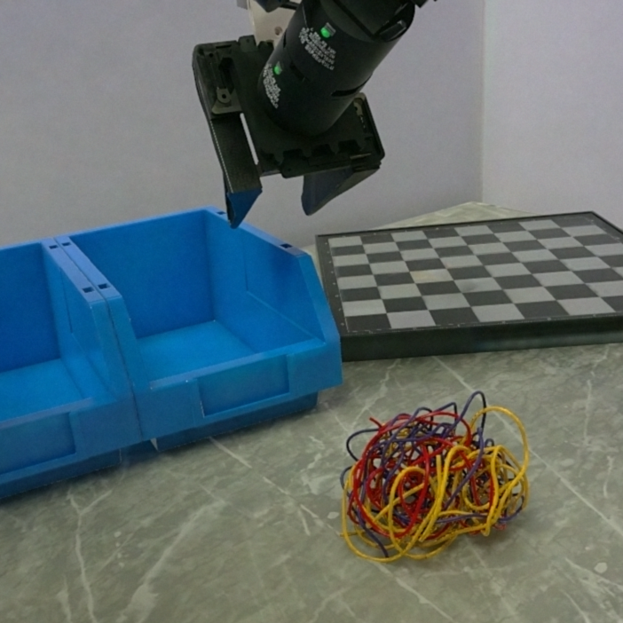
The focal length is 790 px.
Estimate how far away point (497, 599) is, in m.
0.388
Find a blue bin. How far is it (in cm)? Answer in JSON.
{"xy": [206, 294], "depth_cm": 75.6}
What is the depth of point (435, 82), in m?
1.041
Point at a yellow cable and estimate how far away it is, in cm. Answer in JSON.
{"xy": [509, 488], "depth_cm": 40.1}
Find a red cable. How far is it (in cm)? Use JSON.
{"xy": [414, 519], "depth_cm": 40.3}
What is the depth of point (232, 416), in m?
0.543
